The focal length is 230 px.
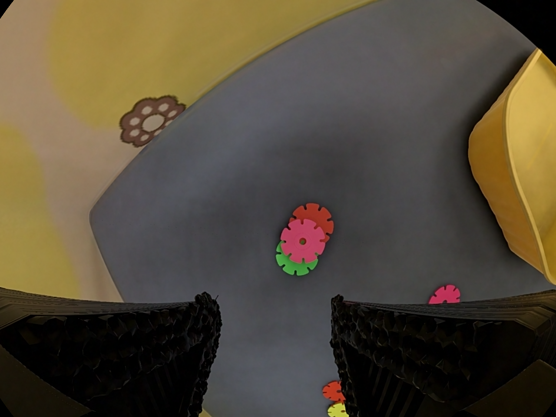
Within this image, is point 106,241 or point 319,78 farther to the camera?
point 106,241

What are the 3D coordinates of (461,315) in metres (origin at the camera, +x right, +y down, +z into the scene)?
(0.026, 0.015, 0.023)

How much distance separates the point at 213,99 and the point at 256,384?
286 millimetres

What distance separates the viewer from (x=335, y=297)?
0.260ft

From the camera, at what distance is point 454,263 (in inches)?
6.00

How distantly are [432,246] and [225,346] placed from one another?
0.212 meters

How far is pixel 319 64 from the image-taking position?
0.164 m

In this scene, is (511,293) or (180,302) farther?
(511,293)

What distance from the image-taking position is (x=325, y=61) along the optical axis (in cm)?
16.3

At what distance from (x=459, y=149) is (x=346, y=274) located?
0.141 metres

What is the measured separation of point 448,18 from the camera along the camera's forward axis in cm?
13.1

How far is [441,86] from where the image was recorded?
14.3 cm

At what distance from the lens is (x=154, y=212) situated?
0.204 meters

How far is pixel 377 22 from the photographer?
14.9 centimetres

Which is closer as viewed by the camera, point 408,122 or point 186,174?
point 408,122

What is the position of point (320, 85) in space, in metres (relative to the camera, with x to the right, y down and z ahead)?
(0.034, -0.098, 0.165)
